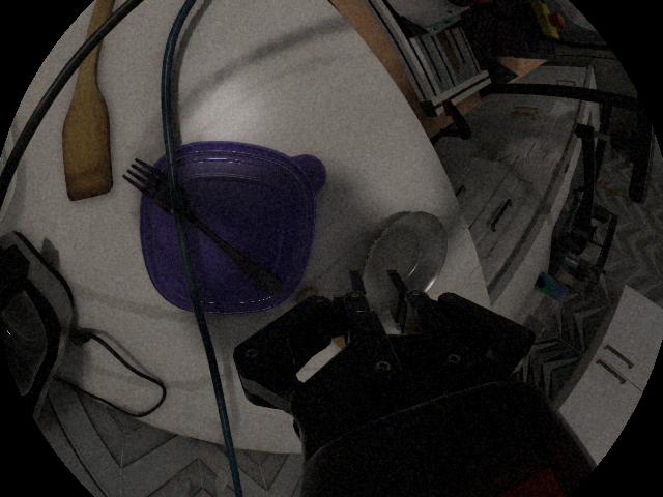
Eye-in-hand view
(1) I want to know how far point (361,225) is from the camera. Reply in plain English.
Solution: Its depth is about 10.2 inches.
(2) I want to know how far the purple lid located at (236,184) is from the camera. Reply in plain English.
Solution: Its depth is about 7.6 inches.
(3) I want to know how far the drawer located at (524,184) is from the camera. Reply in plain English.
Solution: Its depth is about 25.4 inches.
